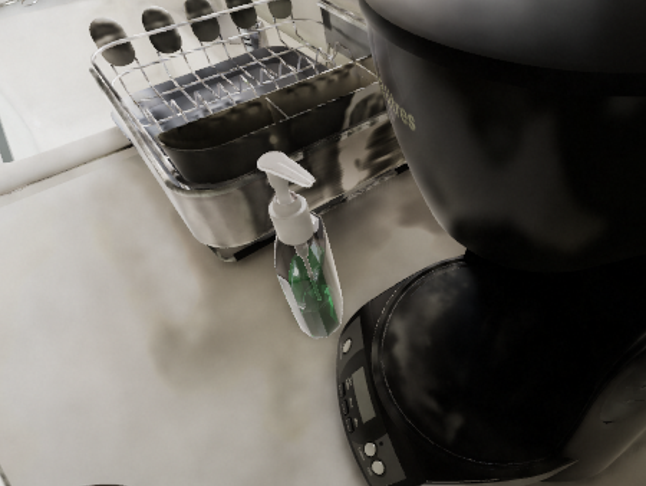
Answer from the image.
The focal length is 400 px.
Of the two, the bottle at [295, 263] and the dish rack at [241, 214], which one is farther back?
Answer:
dish rack
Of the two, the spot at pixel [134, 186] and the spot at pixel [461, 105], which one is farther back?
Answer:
spot at pixel [134, 186]
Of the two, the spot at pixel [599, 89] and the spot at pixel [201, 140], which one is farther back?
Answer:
spot at pixel [201, 140]
